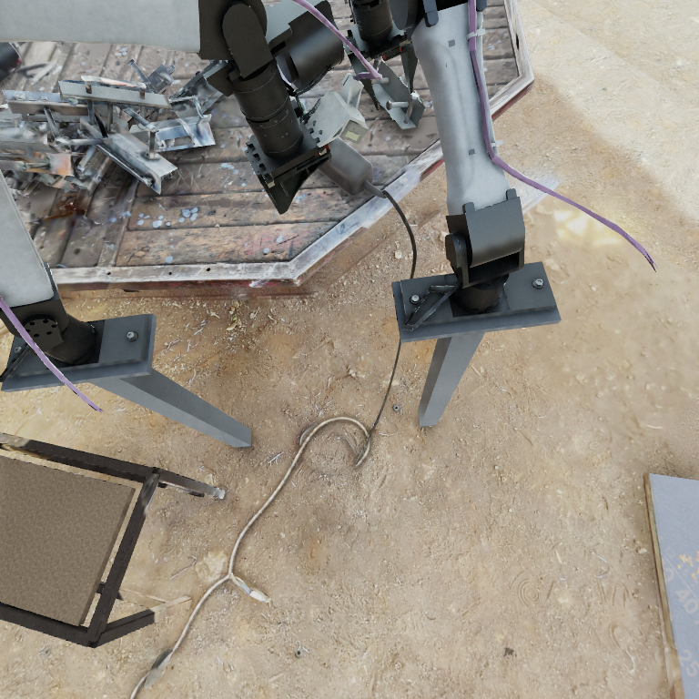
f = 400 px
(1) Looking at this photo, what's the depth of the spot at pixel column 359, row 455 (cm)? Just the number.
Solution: 126.0
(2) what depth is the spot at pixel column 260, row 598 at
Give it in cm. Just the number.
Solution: 110.7
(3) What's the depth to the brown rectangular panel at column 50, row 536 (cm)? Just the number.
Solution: 80.8
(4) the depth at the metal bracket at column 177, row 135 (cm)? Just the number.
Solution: 76.8
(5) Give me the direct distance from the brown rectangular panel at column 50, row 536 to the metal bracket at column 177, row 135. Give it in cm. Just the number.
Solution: 83.2
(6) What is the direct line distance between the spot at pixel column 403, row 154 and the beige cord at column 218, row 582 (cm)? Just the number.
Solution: 119.4
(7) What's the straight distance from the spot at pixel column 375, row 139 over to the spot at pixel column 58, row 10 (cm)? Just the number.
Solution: 55.4
